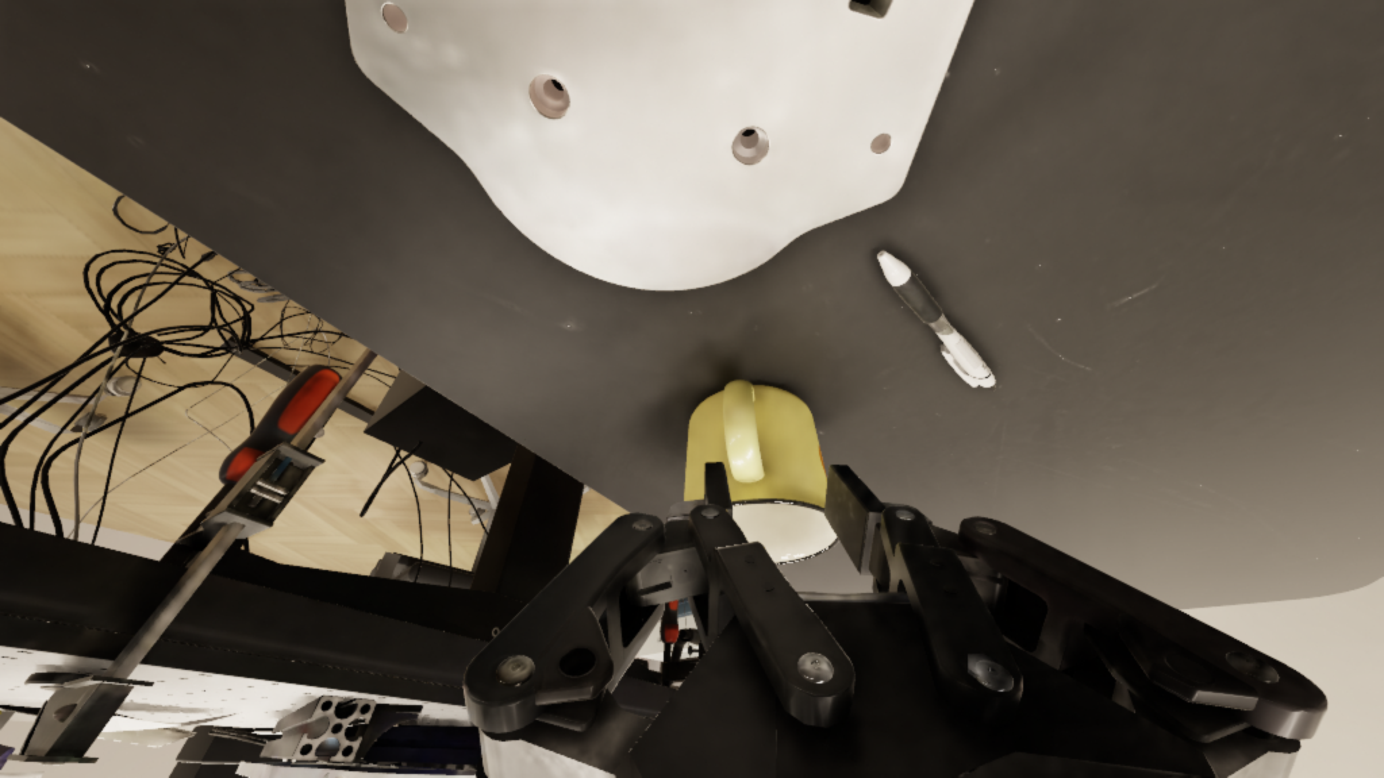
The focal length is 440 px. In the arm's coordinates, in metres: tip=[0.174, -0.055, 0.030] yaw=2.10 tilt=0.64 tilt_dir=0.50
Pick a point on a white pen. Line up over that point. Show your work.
White pen: at (958, 350)
Going straight down, the gripper lands at: (754, 305)
Offset right in the image ≈ 0.115 m
Offset up in the image ≈ -0.020 m
Image right, in the arm's axes = (cos(yaw), sin(yaw)) = (cos(2.10), sin(2.10)) = (-0.505, 0.863)
Image up, in the arm's axes = (-sin(yaw), cos(yaw)) = (-0.863, -0.505)
Move = offset right × image right + offset up × image up = 0.115 × (-0.505, 0.863) + (-0.020) × (-0.863, -0.505) = (-0.041, 0.109) m
Target = tip + move = (0.174, -0.055) + (-0.041, 0.109) = (0.133, 0.054) m
Distance to move = √((-0.041)² + 0.109²) = 0.116 m
Already lined up (within 0.02 m)? 0.116 ≥ 0.02, so no
